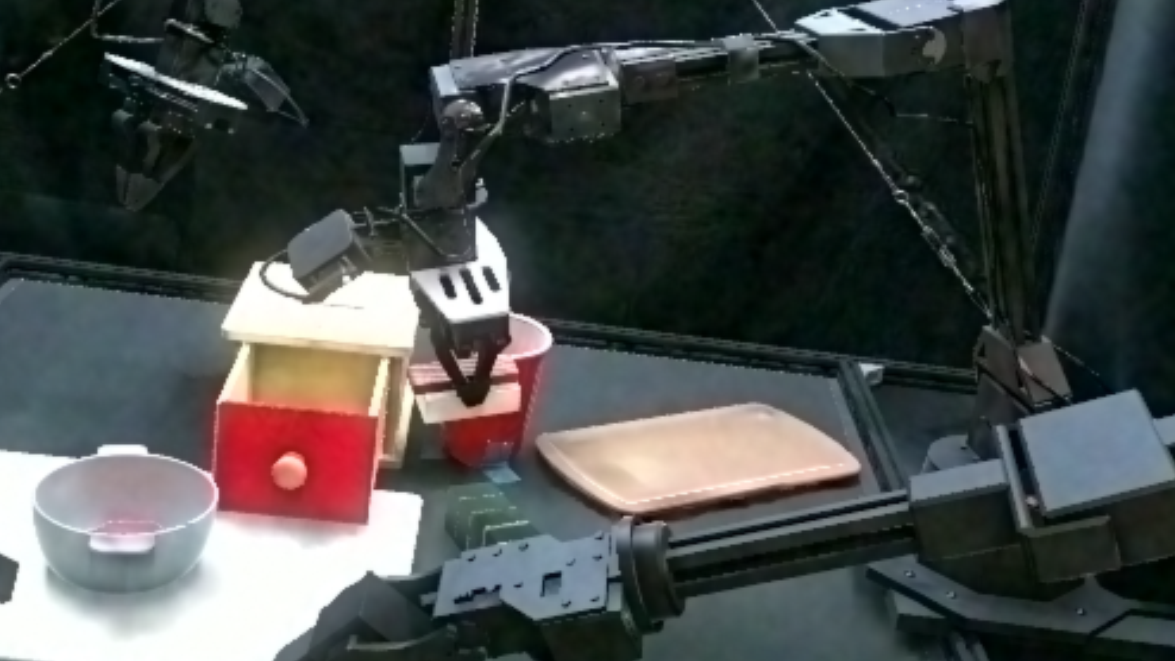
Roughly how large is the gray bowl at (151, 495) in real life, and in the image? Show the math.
Physical size ≈ 11.4 cm
Edges: (33, 519), (214, 519)
Size in the image = 214 - 33 = 181 px
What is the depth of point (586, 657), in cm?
63.3
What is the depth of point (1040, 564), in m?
0.572
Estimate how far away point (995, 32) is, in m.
1.014
